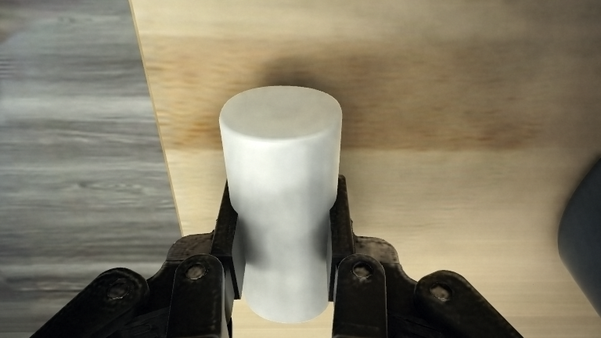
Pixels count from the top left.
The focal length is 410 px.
Question: How much farther into the scene does point (115, 260) lie than point (279, 96)?
A) 82.2cm
B) 135.6cm
Answer: B

Question: Guess how far point (68, 167) is from the lens.
A) 181.5cm
B) 122.0cm
Answer: B

Question: Tell me how far it is between point (265, 224) and point (115, 260).
A) 91.5cm
B) 154.1cm
Answer: B

Question: which is nearer, point (265, 224) or point (577, 195)
A) point (265, 224)
B) point (577, 195)
Answer: A

Question: Which one's nearer, point (280, 312) or point (92, 225)?
A) point (280, 312)
B) point (92, 225)
Answer: A

Question: what's the real distance point (279, 96) to point (280, 312)
A) 4.8cm
B) 7.5cm
C) 11.8cm
D) 3.1cm
Answer: B

